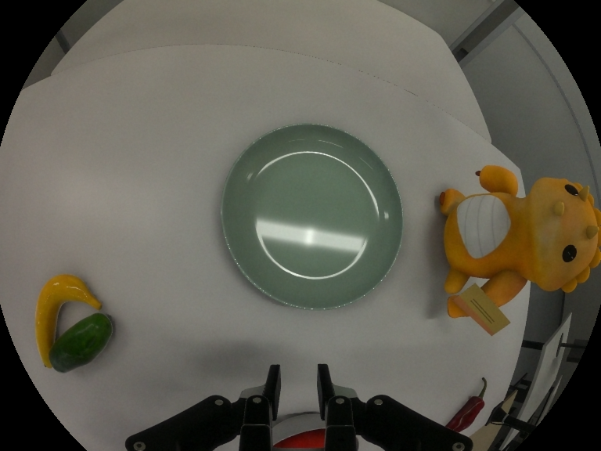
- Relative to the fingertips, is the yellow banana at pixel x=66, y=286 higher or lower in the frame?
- Higher
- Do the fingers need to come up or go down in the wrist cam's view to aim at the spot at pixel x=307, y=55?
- Up
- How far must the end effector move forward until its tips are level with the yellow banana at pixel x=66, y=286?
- 0.7 cm
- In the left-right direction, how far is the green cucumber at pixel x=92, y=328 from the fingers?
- Left by 22.1 cm
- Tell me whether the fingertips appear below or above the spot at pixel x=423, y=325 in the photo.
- Below
